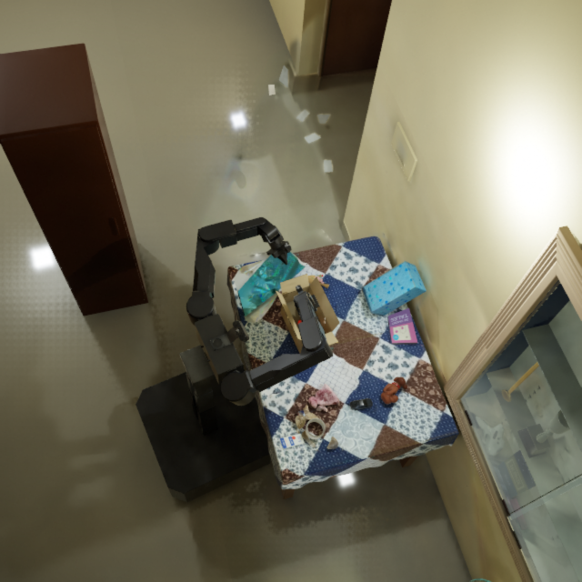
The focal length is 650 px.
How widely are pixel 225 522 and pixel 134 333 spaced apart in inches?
48.94

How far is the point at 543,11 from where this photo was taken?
1.86 m

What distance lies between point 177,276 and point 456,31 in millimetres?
2359

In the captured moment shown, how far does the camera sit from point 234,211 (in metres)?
4.39

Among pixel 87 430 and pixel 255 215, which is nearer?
pixel 87 430

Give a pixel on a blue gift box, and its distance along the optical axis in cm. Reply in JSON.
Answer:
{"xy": [399, 291], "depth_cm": 309.0}

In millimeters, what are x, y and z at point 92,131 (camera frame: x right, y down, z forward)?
(-822, -660, 2669)

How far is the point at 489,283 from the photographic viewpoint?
8.220 ft

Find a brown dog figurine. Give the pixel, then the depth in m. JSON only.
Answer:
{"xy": [387, 394], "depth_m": 2.972}

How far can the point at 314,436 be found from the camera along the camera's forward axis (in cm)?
286.7

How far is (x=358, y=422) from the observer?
2971 millimetres

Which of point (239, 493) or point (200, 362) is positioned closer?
point (200, 362)

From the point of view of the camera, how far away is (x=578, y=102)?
1795 mm

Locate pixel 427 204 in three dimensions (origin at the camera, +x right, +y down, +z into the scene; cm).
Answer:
(61.9, -39.3, 291.8)

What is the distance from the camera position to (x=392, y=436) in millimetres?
2946

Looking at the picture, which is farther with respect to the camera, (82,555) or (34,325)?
(34,325)

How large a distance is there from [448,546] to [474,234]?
5.878 feet

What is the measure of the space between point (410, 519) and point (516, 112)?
2.27 m

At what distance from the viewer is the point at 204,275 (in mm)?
2857
